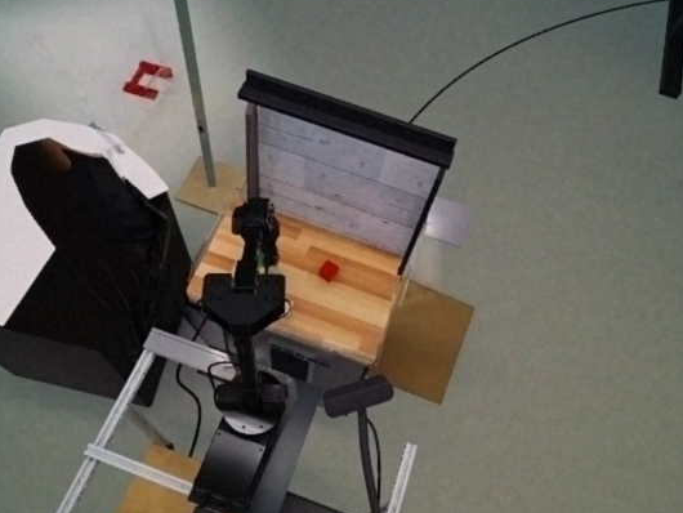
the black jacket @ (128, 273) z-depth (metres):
1.19
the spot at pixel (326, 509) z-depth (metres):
1.07
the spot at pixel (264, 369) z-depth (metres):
1.09
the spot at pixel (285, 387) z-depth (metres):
0.94
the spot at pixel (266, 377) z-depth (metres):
0.99
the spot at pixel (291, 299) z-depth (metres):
1.18
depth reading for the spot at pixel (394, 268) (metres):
1.23
